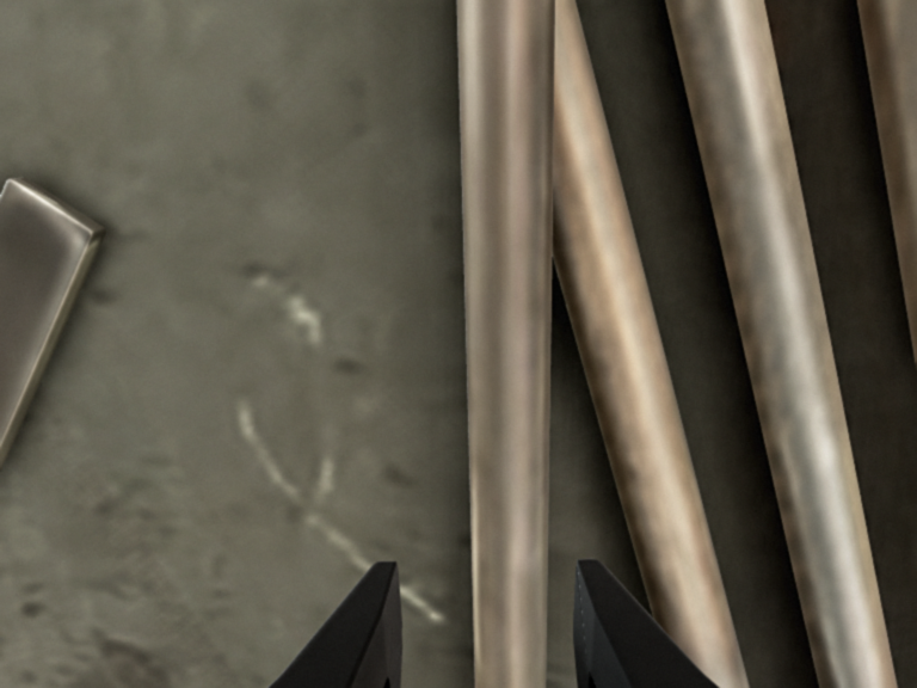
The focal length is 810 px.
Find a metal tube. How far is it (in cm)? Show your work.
Pixel: (519, 259)
Endpoints: (465, 344), (550, 344)
Span in the image = 550 - 465 = 85 px
Real span ~ 1.3 cm
Distance = focal length * real span / span in the image = 810 * 1.3 / 85 = 12.4 cm
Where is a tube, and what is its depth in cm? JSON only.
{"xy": [832, 575], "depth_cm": 13.0}
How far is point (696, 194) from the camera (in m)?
0.14
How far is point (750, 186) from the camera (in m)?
0.12
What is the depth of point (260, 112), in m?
0.14
